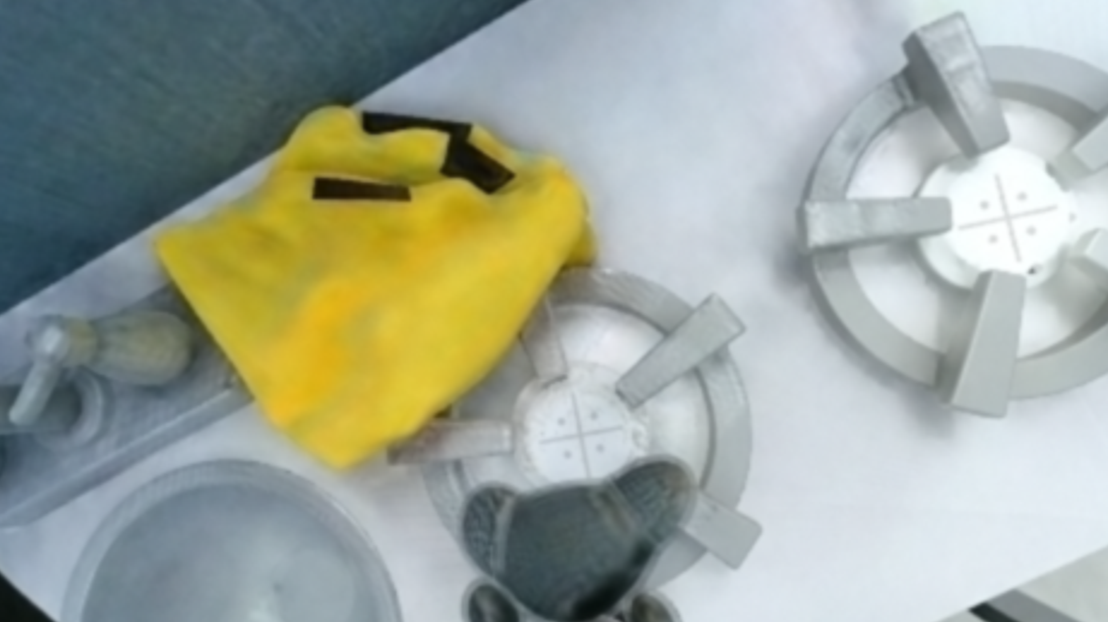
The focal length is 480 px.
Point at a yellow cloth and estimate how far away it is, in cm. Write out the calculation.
Pixel: (388, 229)
Edge pixels: (240, 373), (514, 148)
Span in the image = √((514 − 240)² + (373 − 148)²) = 355 px
Real span ≈ 13.6 cm
Depth = focal length × real span / span in the image = 480 × 13.6 / 355 = 18.4 cm
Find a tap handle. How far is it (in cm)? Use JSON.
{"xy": [169, 354], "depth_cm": 18.5}
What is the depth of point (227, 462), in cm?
21.0
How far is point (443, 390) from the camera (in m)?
0.158
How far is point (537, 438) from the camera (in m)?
0.183
